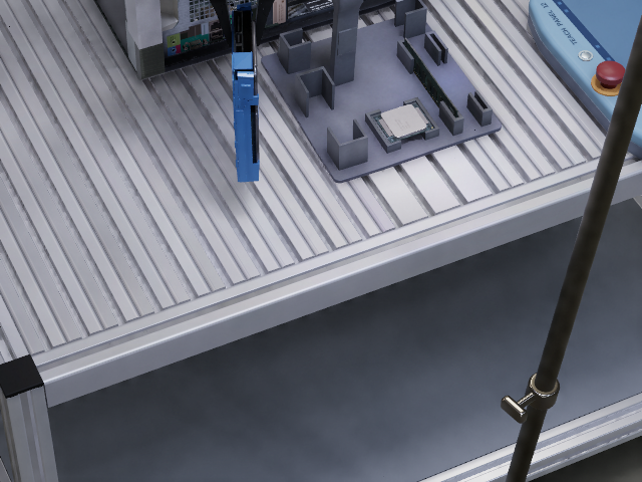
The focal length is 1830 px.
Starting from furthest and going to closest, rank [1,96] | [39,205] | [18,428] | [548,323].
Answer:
[548,323] > [1,96] > [39,205] > [18,428]

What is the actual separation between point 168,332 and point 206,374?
617mm

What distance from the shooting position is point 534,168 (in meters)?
2.04

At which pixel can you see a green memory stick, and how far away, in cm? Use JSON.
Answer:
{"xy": [422, 70], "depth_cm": 210.3}

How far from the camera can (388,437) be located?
95.10 inches

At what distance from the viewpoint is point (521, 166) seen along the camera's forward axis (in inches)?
80.30

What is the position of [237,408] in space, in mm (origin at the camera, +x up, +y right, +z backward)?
(-223, -112, -2444)

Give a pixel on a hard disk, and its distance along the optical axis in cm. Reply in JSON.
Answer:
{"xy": [245, 162], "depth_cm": 190.6}

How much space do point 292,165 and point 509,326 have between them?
62.3 cm

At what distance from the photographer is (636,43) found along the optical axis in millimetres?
1536

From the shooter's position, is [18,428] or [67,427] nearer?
[18,428]

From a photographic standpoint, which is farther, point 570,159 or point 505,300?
point 505,300

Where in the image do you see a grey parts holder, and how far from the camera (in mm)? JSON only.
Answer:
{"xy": [320, 81], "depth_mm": 2089}

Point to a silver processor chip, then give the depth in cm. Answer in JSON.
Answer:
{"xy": [389, 121], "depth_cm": 205.7}

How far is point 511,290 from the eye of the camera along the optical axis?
8.499 feet

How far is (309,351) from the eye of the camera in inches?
98.83

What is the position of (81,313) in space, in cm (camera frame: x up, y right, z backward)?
(-7.5, -24.6, -188.6)

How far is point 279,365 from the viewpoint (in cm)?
249.4

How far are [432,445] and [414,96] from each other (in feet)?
1.74

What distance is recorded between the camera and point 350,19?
6.726ft

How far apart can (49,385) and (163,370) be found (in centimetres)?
65.9
